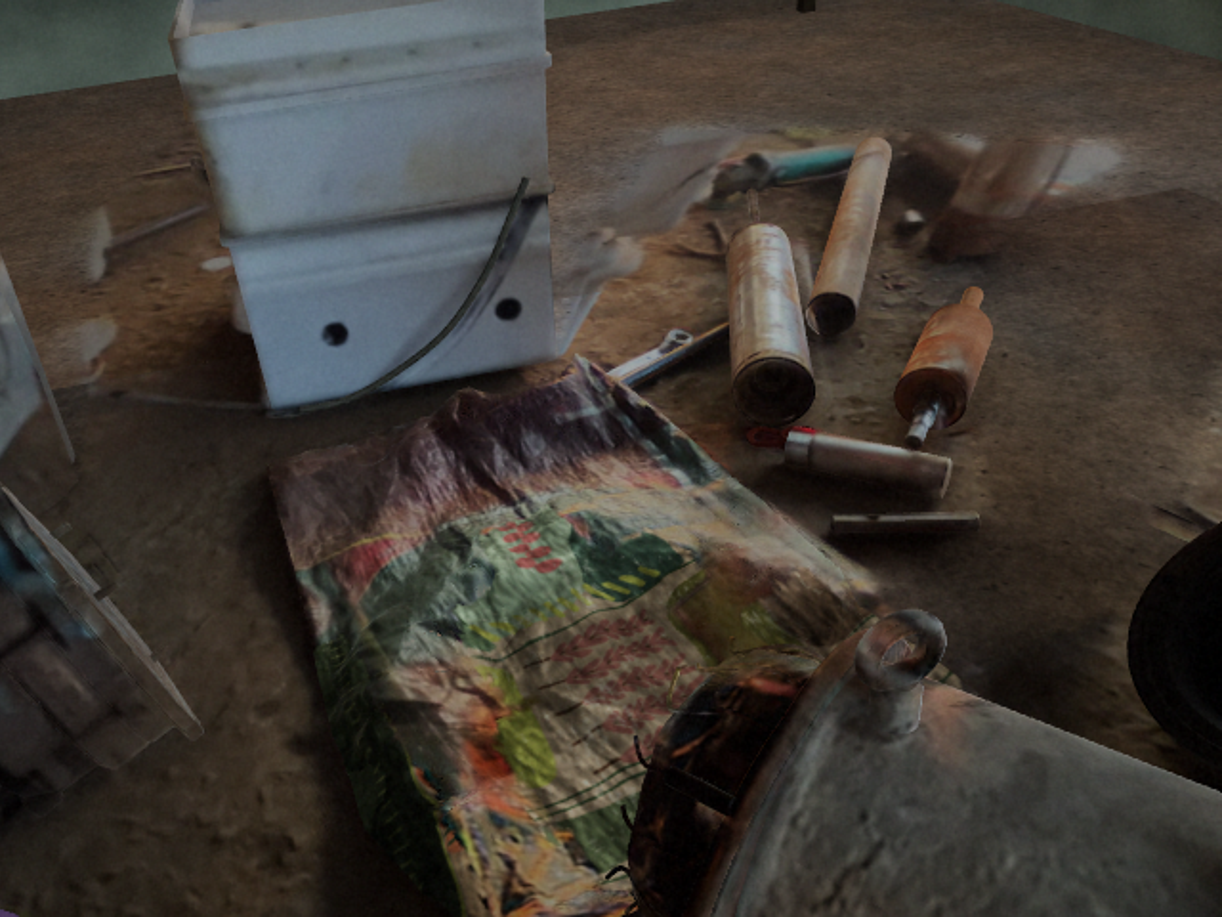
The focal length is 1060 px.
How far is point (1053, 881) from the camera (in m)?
0.448
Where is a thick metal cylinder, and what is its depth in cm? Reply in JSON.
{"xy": [783, 360], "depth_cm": 126.9}
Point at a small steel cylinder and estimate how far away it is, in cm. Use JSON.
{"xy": [802, 451], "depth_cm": 117.6}
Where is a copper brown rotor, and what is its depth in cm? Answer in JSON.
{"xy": [948, 386], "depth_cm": 119.3}
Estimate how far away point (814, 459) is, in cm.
117.3
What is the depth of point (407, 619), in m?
1.003
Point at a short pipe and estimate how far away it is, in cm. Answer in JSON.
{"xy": [965, 518], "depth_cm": 107.4}
